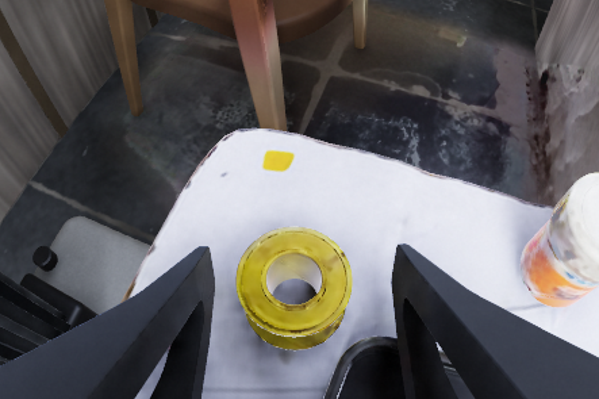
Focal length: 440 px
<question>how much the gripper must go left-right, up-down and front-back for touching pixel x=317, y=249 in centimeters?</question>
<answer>0.4 centimeters to the right, 0.1 centimeters up, 0.5 centimeters forward</answer>
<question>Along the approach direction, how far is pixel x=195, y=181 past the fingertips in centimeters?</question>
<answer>roughly 4.6 centimeters</answer>
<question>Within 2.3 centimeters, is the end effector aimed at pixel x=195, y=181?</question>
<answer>no</answer>
